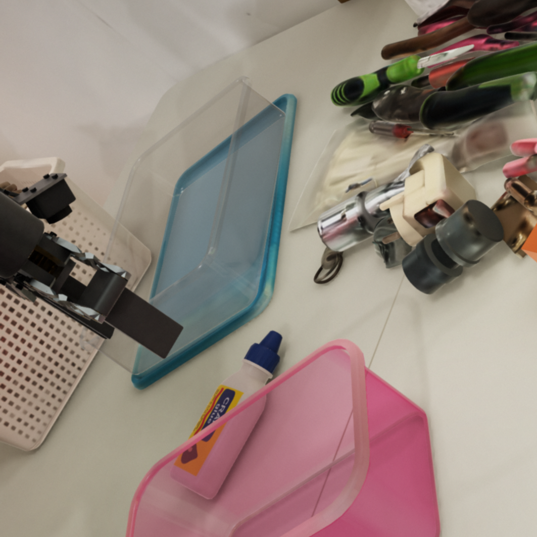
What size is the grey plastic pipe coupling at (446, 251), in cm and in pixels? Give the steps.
True size ≈ 6.6 cm
Endpoints: (409, 281), (494, 213)
Size in the image = √((494 − 409)² + (281 − 213)²) = 109 px
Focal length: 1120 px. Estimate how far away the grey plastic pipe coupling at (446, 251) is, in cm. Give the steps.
Depth = focal length × true size / size in the image = 1120 × 6.6 / 109 = 67.8 cm
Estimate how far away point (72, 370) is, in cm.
101.8
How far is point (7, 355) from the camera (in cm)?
98.8
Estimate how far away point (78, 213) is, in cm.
101.9
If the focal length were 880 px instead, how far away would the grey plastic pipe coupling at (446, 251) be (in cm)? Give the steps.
Depth = focal length × true size / size in the image = 880 × 6.6 / 109 = 53.3 cm
